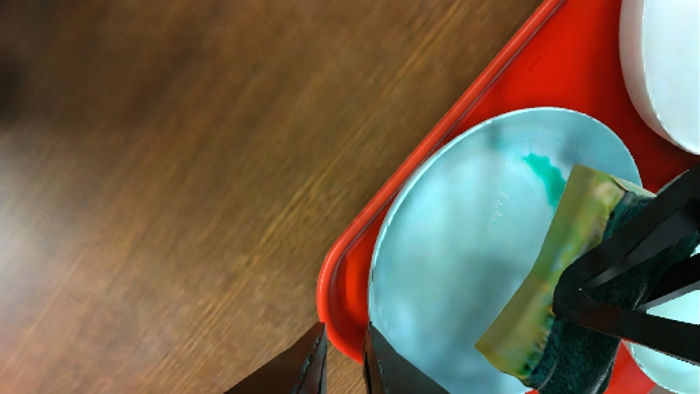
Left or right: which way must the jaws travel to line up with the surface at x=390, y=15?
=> Right
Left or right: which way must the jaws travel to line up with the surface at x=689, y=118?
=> Right
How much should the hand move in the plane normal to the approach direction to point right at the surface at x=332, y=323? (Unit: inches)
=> Left by 0.3 in / down by 0.5 in
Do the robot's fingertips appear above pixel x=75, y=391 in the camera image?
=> Yes
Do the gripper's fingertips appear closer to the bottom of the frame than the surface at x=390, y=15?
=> Yes
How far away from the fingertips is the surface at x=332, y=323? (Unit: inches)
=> Approximately 1.1 in
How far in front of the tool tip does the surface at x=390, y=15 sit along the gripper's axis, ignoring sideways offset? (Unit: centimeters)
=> Approximately 5.6 cm
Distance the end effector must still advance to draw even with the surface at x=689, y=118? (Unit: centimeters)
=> Approximately 10.7 cm
